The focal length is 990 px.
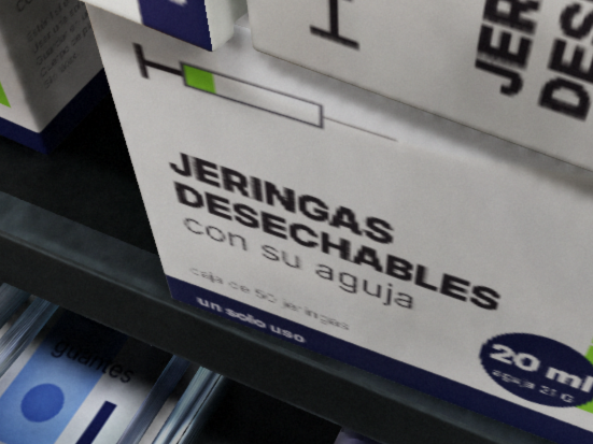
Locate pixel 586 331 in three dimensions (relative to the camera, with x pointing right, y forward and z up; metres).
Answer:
(0.099, 0.330, -0.037)

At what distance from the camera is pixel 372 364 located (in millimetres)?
424

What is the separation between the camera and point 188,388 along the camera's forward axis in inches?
37.89

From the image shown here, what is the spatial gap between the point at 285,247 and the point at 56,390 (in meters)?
0.588

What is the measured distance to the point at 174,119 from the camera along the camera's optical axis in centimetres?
34.3

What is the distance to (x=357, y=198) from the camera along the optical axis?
12.98 inches

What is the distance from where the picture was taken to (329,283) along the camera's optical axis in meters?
0.384

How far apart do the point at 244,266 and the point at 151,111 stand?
85 mm

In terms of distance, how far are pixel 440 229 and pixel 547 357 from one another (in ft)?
0.239

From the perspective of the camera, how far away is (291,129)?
0.317 meters

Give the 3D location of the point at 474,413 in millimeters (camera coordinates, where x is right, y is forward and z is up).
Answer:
(76, 420, -83)

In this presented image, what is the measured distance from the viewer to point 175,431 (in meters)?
0.979

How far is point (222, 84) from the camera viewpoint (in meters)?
0.315

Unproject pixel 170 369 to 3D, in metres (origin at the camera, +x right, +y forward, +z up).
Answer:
(-0.114, 0.929, -0.136)

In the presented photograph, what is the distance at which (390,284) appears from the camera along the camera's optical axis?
1.194 ft
